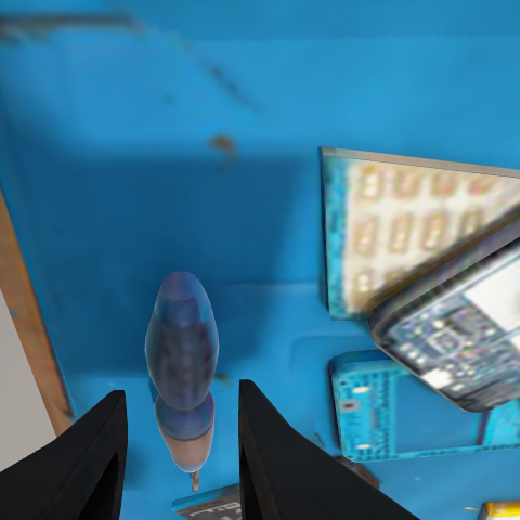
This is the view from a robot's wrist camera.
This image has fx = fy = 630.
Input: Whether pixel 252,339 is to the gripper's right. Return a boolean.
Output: true
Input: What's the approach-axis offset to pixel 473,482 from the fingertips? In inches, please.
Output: 1.7 inches.
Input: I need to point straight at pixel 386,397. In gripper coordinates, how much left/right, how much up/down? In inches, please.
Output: You'd move 2.1 inches to the right and 0.4 inches down.
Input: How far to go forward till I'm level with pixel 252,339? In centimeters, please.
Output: About 1.6 centimeters along the axis.
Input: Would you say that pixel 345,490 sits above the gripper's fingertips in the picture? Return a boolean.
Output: False.
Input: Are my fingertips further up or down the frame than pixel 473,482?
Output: In the frame, the fingertips appear further up.
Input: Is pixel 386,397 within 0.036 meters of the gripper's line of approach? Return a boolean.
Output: false
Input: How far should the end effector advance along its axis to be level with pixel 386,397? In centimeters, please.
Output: I'd say 1.7 centimeters.
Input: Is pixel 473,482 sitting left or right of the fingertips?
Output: Easy: right.
